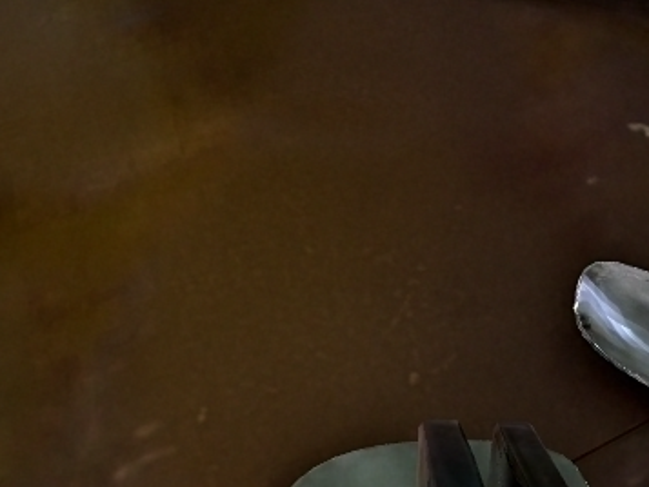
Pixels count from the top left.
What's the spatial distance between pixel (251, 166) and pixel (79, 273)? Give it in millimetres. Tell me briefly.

From pixel (251, 166) to pixel (79, 273) it is 69 millimetres.

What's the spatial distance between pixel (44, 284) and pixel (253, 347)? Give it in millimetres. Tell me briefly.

From pixel (44, 284) to pixel (253, 347) it is 70 millimetres.

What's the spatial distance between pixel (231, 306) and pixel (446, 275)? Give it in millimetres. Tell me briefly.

From pixel (231, 306) to pixel (446, 275) it is 69 millimetres.

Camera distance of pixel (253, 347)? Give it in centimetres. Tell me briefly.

From where the picture was taken, pixel (253, 347) is about 28.7 centimetres away.

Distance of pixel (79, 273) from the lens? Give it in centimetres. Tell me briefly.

Pixel (79, 273) lies at roughly 29.9 centimetres from the camera.

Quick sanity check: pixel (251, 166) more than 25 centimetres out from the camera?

yes

